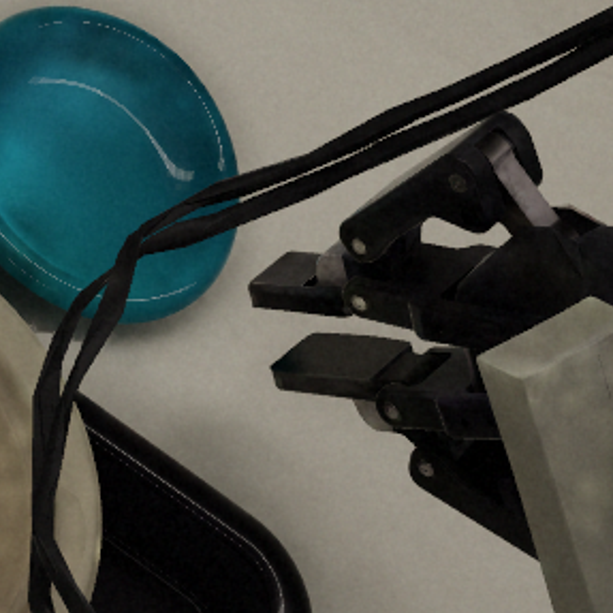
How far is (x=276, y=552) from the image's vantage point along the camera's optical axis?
1483 millimetres

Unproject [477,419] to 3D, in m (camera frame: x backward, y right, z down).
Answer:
(-1.450, 0.046, 0.031)

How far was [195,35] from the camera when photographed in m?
1.588

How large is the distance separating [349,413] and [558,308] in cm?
15.2

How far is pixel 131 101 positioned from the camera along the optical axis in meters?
1.561

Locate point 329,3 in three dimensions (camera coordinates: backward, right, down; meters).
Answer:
(-1.620, 0.007, -0.092)

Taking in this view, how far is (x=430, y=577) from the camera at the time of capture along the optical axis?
1.547 m

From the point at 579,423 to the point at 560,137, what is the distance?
1.103 feet

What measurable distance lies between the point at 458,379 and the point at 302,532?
9.0 centimetres

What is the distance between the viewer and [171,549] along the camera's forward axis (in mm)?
1490

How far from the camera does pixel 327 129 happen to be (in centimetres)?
159.8

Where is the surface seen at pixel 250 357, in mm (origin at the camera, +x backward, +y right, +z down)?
(-1548, -16, 15)

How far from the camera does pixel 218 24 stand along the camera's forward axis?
5.231ft

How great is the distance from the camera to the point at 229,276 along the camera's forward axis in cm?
155.7

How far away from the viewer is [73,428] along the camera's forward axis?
1.455m
